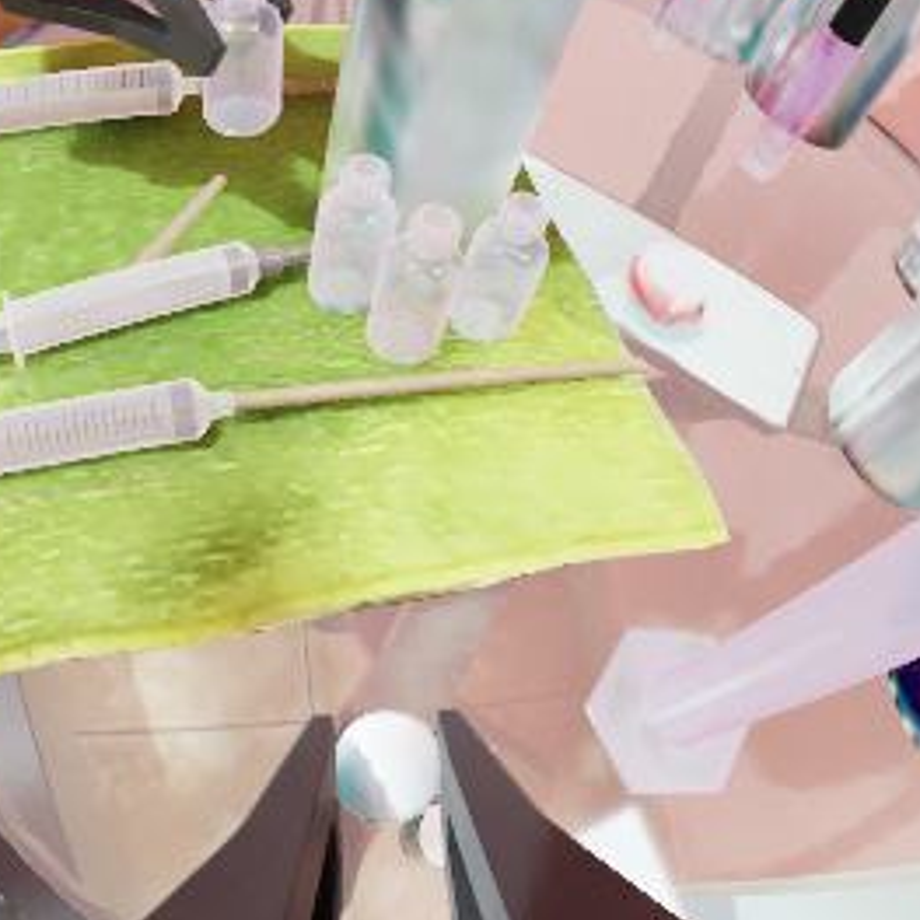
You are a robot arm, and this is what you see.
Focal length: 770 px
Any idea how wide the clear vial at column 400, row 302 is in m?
about 0.021 m
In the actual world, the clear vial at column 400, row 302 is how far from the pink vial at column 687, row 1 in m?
about 0.307 m
